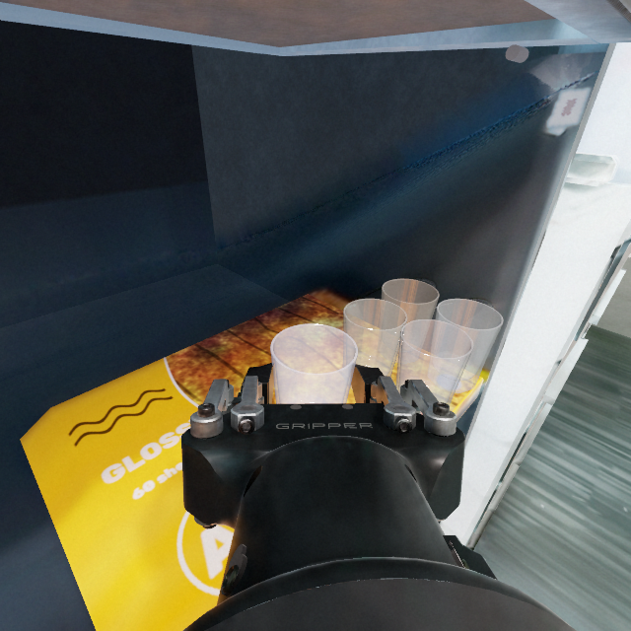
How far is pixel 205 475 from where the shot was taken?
0.10 metres

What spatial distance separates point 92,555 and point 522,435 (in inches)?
14.89

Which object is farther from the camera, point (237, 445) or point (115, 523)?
point (115, 523)

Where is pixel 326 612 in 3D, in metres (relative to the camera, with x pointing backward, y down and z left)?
(-0.034, 0.028, -0.001)

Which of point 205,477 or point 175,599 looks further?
point 175,599

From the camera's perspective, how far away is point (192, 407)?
286mm

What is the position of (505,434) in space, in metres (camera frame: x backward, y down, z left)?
(-0.372, 0.124, -0.199)

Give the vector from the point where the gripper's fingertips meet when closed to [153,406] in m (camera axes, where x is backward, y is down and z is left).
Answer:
(-0.053, 0.040, 0.128)

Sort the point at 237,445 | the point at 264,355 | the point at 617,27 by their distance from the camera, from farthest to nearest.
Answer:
the point at 264,355 > the point at 617,27 > the point at 237,445

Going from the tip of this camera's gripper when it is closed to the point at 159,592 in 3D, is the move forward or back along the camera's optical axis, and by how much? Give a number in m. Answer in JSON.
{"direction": "back", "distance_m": 0.054}

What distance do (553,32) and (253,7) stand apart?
0.531ft

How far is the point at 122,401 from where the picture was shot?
289 mm

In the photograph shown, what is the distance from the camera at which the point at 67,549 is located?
207 mm

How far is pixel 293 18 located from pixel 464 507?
52.4 cm

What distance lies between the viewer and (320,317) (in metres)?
0.41

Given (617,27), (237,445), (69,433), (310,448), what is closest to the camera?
(310,448)

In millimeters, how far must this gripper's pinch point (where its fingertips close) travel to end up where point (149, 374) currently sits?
171

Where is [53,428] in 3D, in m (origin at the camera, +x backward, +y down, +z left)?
(-0.267, 0.085, 0.197)

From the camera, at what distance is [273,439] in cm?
11.2

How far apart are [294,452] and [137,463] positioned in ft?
0.67

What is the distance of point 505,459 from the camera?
1.285ft

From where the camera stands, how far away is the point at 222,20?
220 millimetres

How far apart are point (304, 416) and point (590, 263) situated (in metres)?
0.26

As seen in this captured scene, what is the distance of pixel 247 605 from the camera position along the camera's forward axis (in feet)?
0.12

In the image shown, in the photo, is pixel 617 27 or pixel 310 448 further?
pixel 617 27

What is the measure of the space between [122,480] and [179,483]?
37 millimetres

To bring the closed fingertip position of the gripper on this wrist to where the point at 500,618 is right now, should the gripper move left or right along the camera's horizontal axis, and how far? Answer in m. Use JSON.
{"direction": "right", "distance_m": 0.021}
